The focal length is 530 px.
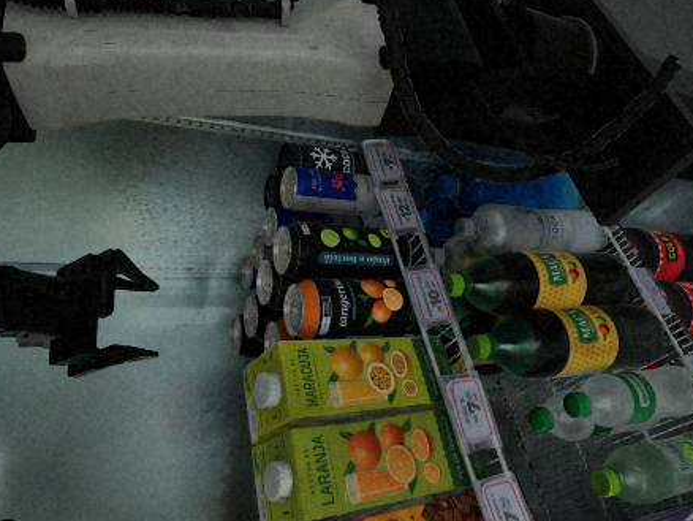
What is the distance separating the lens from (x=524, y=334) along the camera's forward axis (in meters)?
0.634

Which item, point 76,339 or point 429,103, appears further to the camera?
point 76,339

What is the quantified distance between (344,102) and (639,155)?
0.181 meters

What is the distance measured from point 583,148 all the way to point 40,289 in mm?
437

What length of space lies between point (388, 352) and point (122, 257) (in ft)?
0.975

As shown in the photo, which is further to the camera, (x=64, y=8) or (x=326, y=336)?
(x=326, y=336)

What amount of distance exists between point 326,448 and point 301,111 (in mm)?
292

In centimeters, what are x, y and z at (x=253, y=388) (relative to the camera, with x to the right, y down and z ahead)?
(-8.4, 11.7, 49.6)

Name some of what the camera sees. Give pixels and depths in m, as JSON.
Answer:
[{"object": "clear bottle", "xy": [663, 387], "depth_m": 0.662}, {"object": "light green capped bottle", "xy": [658, 472], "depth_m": 0.585}, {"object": "chocolate drink price tag", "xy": [510, 517], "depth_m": 0.473}, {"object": "dark green soda bottles", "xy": [611, 325], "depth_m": 0.684}, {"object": "green juice carton", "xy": [426, 464], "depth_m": 0.496}, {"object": "white price tag", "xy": [440, 308], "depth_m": 0.575}]

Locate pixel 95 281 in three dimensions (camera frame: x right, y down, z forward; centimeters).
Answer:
(-24.9, 2.0, 54.1)

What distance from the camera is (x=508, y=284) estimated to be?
0.677m

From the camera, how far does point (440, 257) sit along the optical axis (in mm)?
790

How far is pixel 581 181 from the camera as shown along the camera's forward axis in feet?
1.160

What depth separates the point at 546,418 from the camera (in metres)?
0.666

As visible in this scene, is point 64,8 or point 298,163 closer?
point 64,8

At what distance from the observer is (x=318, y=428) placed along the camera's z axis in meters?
0.473

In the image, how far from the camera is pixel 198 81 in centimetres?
28.5

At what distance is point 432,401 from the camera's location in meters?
0.533
